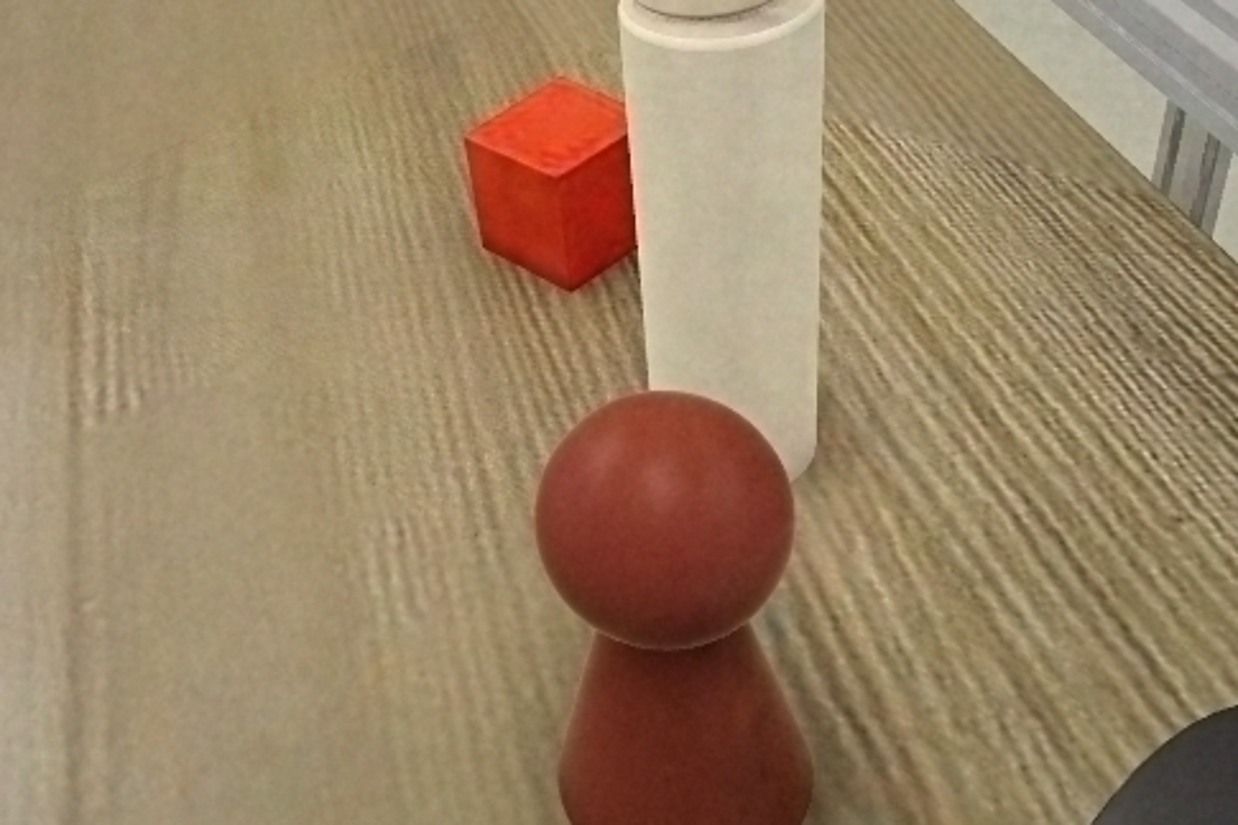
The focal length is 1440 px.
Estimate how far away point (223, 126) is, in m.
0.386
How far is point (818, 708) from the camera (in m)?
0.222
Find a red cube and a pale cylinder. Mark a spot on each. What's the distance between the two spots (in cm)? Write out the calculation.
Red cube: at (575, 220), depth ≈ 29.8 cm
Pale cylinder: at (687, 159), depth ≈ 21.1 cm
Offset in the image plane ≈ 1.0 cm
Depth offset = 29.8 − 21.1 = 8.7 cm
Total distance = √(offset in the image plane² + depth offset²) = √(1.0² + 8.7²) = 8.8 cm
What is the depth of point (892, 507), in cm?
25.0
